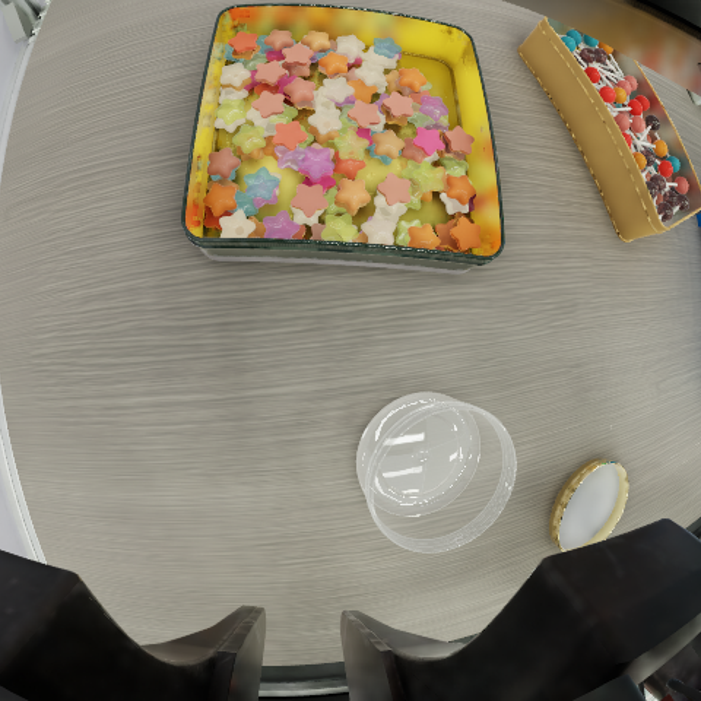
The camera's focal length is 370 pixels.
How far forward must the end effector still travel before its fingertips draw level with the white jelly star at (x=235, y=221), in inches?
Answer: 4.5 inches more.
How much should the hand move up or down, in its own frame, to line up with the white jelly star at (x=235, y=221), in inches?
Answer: In the gripper frame, the vertical correction needed to align with the white jelly star at (x=235, y=221) is 5.4 inches up.
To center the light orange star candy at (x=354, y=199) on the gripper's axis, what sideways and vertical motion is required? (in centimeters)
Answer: The gripper should go 2.9 centimeters right and 15.0 centimeters up.
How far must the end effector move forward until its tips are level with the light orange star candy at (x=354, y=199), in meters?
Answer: About 0.117 meters, forward only.
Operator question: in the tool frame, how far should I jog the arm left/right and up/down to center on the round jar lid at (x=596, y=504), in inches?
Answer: Go 9.8 inches right and 2.5 inches down.
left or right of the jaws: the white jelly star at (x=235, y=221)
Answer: Left for the white jelly star at (x=235, y=221).
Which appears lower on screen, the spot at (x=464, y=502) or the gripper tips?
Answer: The gripper tips are lower in the photo.
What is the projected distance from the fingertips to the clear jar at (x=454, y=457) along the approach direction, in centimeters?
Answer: 11.1 centimeters ahead.
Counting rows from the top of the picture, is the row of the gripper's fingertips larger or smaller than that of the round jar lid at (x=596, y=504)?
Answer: The row number is larger for the gripper's fingertips.
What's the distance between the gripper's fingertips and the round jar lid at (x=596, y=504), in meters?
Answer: Estimated at 0.277 meters.
